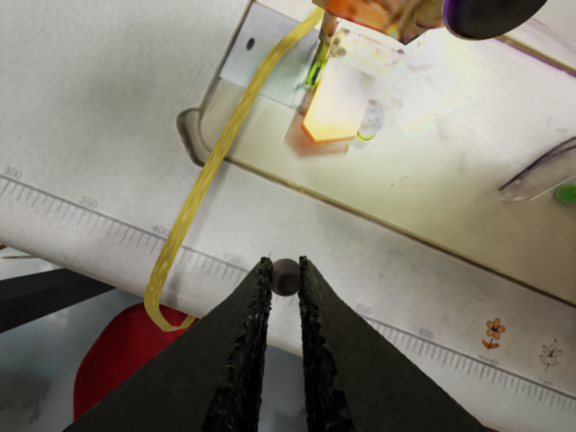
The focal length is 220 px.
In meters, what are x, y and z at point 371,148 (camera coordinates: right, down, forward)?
(0.062, -0.050, 0.161)

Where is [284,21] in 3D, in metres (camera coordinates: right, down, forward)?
(-0.003, -0.145, 0.161)

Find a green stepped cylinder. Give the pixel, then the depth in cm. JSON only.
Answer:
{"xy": [568, 191], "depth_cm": 16.1}

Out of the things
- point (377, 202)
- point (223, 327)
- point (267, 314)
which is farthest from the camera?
point (377, 202)

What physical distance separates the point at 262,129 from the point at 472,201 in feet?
0.552

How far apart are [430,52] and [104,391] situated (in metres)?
0.692

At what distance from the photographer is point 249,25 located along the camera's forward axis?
0.158 m

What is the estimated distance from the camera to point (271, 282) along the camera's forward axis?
0.098 metres

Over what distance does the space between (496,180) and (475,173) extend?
18mm

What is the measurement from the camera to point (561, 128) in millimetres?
175

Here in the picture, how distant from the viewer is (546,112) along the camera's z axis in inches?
6.88

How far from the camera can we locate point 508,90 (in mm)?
173

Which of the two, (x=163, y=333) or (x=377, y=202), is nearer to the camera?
(x=377, y=202)

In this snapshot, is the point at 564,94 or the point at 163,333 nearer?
the point at 564,94

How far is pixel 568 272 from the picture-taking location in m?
0.169

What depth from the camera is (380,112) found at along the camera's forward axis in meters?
0.163

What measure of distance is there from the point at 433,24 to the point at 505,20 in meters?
0.049

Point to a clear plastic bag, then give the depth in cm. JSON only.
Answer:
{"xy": [533, 183], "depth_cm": 16.7}

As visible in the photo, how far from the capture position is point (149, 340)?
420 mm
